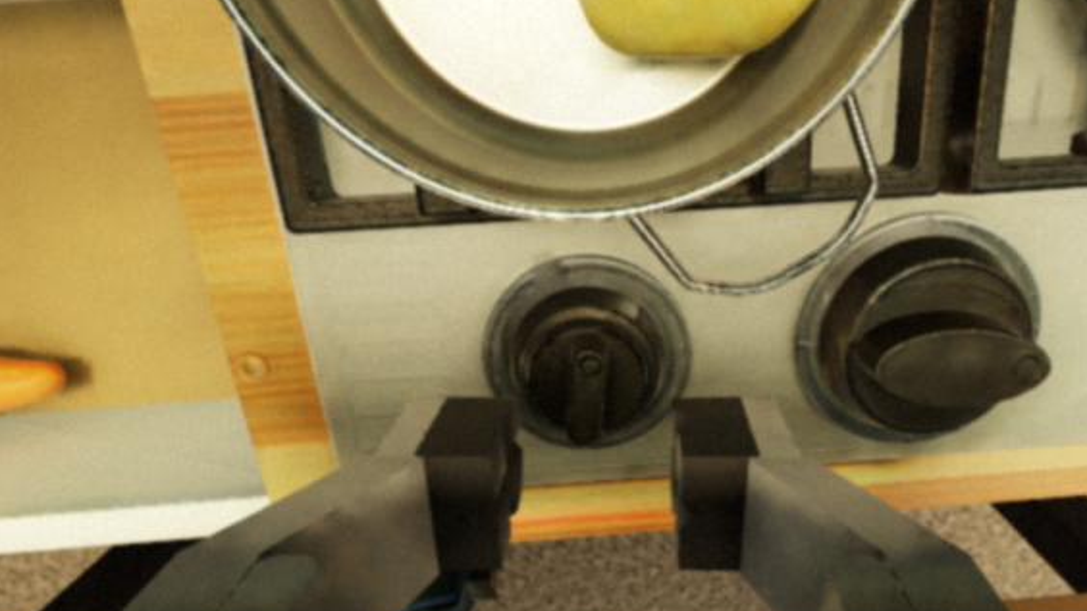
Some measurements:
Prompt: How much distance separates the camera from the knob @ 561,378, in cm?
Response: approx. 13.0 cm

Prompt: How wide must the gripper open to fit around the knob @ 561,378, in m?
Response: approx. 0.035 m

